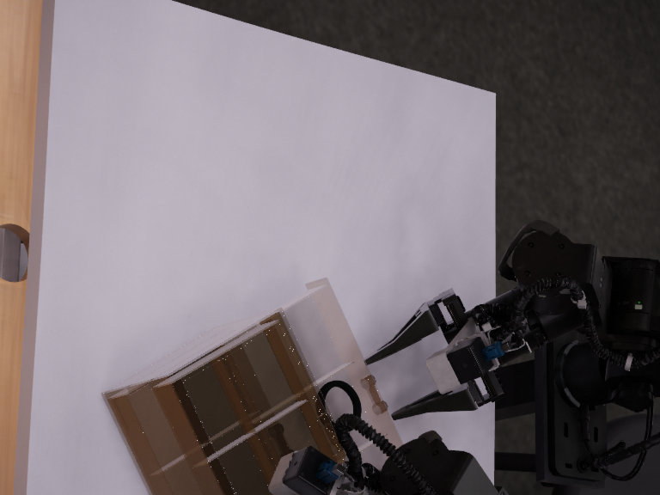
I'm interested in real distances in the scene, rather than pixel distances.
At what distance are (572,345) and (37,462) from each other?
0.596 metres

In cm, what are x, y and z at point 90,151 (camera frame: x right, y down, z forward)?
(-20.4, -8.2, 187.9)

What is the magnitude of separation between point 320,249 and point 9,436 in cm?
36.4

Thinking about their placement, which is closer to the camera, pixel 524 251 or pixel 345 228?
pixel 524 251

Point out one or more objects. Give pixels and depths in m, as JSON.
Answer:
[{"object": "black ring", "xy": [351, 392], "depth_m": 1.941}]

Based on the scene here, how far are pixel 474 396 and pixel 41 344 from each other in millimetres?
390

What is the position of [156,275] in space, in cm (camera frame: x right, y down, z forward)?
(-14.9, 2.4, 189.6)

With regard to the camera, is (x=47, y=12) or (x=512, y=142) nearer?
(x=47, y=12)

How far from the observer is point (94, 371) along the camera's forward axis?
1838 millimetres

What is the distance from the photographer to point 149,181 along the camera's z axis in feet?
6.269

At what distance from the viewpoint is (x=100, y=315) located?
6.077 feet

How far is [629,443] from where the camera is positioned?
2570mm

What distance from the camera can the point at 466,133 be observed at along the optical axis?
7.070 feet

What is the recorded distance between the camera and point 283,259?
6.509ft

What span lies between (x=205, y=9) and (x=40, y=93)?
94.0 cm

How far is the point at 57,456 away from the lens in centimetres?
179.9

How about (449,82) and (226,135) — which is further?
(449,82)

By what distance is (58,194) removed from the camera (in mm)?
1851
